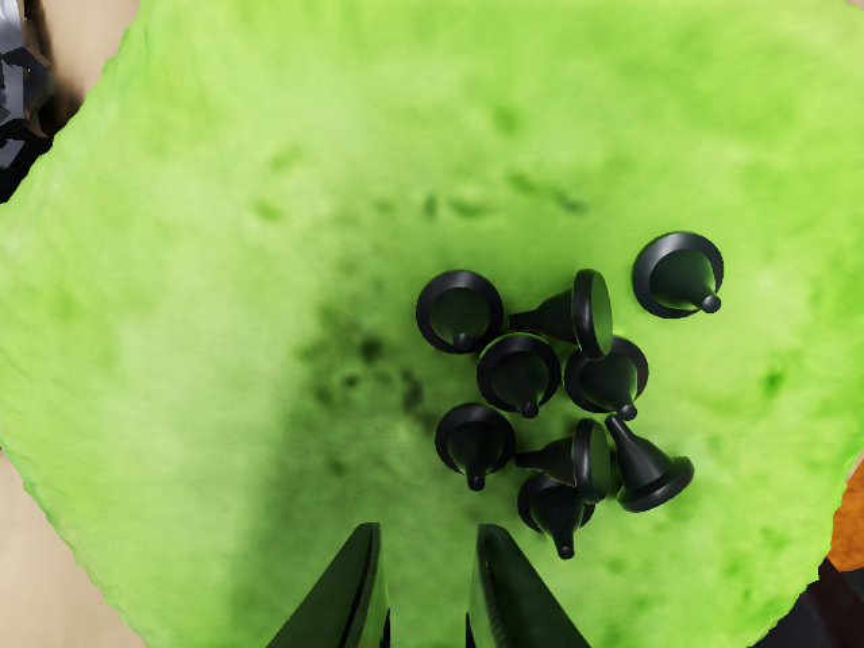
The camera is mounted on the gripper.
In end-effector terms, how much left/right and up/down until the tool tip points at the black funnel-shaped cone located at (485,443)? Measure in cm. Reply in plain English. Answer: The gripper is lined up with the black funnel-shaped cone located at (485,443) once it moves 1.1cm to the right and 0.5cm up.
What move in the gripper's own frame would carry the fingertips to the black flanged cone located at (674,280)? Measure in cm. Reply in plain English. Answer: In the end effector's own frame, reaching the black flanged cone located at (674,280) takes a move of 4.1cm to the right, 3.7cm up and 2.4cm forward.
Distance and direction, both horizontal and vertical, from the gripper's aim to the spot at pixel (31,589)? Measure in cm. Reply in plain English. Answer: Along its own axes, the gripper should go toward the spot at pixel (31,589) by 11.5cm to the left and 7.2cm down.
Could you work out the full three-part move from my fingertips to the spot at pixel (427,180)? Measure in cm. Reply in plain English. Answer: Your fingertips get to the spot at pixel (427,180) if you move the hand 0.0cm to the right, 5.1cm up and 3.5cm forward.
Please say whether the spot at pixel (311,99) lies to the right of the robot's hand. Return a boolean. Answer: false
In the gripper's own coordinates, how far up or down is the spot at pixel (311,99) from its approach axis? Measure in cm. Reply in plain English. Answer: In the tool frame, the up-or-down offset from the tool line to the spot at pixel (311,99) is 6.4cm up.
